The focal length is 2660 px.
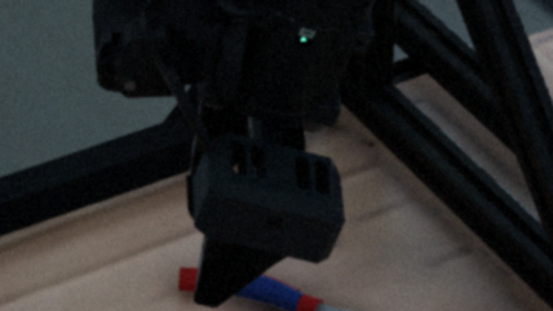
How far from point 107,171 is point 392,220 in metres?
0.147

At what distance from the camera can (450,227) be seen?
4.418ft

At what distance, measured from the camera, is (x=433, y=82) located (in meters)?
1.448

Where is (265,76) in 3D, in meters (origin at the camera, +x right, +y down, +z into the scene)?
(-0.005, -0.034, 1.133)

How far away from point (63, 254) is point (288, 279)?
113 mm

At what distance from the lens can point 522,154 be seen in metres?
1.273

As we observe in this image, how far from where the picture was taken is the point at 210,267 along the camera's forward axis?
1.162 metres

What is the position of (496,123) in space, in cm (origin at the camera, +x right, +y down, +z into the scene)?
(11.6, -1.7, 140.5)

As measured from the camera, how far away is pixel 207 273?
45.88 inches

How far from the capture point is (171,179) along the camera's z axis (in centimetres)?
137.8

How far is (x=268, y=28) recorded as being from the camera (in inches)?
44.17

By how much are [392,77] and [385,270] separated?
0.440 feet

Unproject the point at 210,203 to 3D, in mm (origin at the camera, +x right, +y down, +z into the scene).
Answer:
(-27, 20, 1092)

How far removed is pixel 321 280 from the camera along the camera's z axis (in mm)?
1313

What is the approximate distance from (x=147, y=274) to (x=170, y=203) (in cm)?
5.8

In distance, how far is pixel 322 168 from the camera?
112.2 cm
